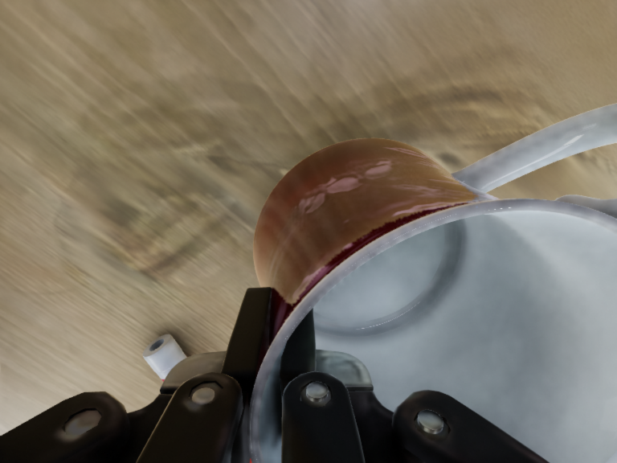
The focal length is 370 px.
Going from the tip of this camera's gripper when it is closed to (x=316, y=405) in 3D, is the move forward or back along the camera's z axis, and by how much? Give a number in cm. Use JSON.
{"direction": "back", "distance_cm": 4.8}

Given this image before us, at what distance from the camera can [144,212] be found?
7.63 inches

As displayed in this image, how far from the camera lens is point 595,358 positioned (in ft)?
0.30

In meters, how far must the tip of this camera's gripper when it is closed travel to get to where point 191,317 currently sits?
0.12

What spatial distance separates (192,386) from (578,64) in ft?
0.68

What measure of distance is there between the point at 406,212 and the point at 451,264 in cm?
9.9

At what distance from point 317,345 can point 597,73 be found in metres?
0.18

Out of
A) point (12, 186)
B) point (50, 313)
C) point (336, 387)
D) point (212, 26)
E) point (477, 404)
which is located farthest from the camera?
point (50, 313)

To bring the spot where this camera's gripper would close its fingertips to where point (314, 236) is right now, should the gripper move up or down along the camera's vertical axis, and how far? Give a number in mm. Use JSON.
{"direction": "up", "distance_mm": 24}

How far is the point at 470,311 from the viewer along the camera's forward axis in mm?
141

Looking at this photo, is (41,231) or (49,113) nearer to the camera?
(49,113)

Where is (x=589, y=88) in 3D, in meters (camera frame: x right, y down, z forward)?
(0.133, -0.068, 0.175)

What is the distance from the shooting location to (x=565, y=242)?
8.0 centimetres

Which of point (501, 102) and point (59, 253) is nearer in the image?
point (501, 102)

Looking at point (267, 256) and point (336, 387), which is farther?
point (267, 256)

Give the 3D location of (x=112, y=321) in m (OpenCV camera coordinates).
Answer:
(-0.114, 0.052, 0.217)

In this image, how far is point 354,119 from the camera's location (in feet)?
0.59

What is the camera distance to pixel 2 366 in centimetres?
22.7

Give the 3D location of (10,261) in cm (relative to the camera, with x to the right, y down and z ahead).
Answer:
(-16.3, 1.6, 20.3)

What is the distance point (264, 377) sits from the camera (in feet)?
0.22

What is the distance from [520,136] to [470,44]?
0.05m

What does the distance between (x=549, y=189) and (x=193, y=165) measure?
0.18m

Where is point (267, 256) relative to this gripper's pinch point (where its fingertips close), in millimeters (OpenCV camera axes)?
(-5, -17, 14)

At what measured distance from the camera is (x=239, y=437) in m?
0.07

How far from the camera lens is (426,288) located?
16.6 centimetres

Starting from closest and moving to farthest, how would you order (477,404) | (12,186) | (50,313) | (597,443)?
(597,443) < (477,404) < (12,186) < (50,313)

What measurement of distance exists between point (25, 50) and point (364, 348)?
0.657 ft
